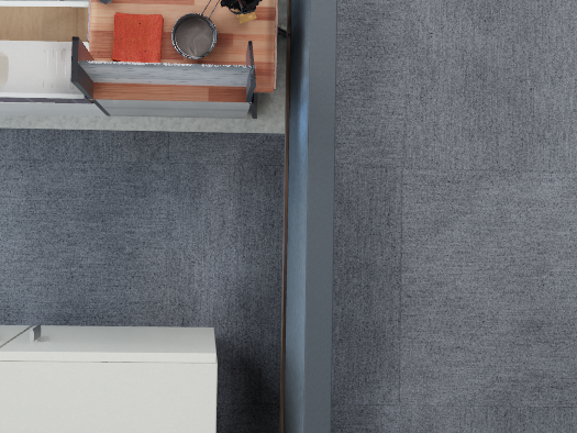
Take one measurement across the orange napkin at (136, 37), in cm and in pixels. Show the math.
Physical size ≈ 10.4 cm
Opposite edges: (114, 36), (162, 39)
Size in pixels = √((162 - 114)² + (39 - 36)²) = 48 px
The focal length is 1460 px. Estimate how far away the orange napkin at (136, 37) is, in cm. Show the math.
Depth = focal length × physical size / size in pixels = 1460 × 10.4 / 48 = 316.3 cm
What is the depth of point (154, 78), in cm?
303.0
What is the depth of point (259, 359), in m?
3.683
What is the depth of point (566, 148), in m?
3.787
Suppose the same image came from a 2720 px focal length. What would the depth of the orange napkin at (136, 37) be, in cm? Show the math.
Depth = focal length × physical size / size in pixels = 2720 × 10.4 / 48 = 589.3 cm
